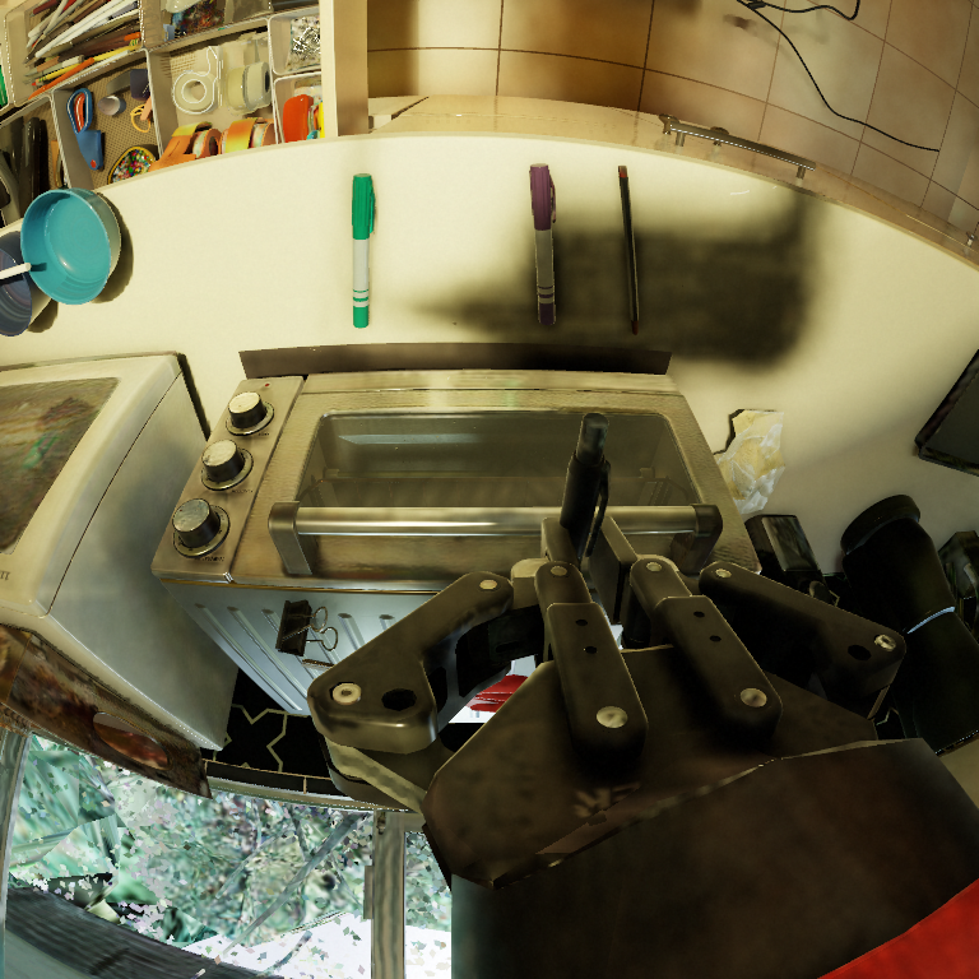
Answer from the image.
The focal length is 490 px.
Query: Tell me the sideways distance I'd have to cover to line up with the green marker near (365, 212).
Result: left by 12.1 centimeters
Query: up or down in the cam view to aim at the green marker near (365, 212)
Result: up
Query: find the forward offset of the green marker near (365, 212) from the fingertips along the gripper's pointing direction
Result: 23.5 centimeters
